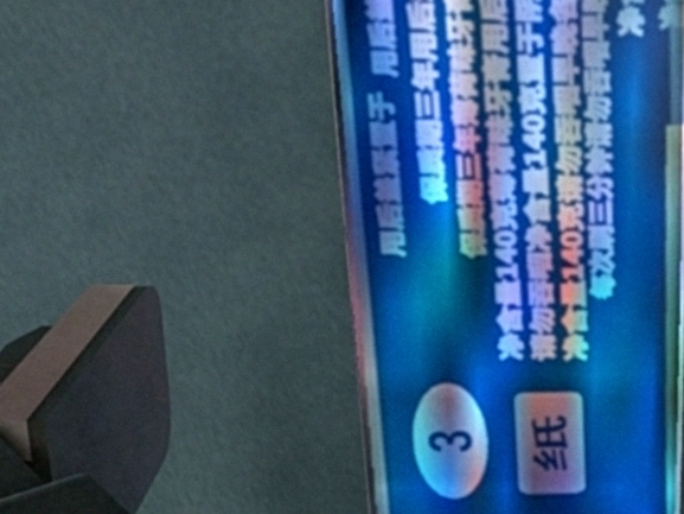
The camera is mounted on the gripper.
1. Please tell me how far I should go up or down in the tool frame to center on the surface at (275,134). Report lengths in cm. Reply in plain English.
Relative to where the jaws point in the wrist view, the surface at (275,134) is 0.9 centimeters up.
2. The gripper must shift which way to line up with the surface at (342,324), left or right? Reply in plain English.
In the photo, the surface at (342,324) is found to the left of the gripper.
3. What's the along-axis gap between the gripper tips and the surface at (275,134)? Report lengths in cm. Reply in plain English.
To be level with the surface at (275,134), the gripper must still advance 6.7 centimeters.
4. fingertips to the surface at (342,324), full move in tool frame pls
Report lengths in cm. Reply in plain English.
Using the gripper's own axes, the move from the fingertips to the surface at (342,324) is 3.3 centimeters left, 2.5 centimeters down and 6.7 centimeters forward.
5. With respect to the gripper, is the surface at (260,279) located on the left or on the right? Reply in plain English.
Relative to the end effector, the surface at (260,279) falls on the left.
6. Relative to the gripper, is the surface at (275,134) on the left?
yes
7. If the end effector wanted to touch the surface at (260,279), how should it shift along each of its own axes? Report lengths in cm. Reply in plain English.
Measured from the fingertips in the end effector's frame, the surface at (260,279) lies 4.7 centimeters left, 1.7 centimeters down and 6.7 centimeters forward.
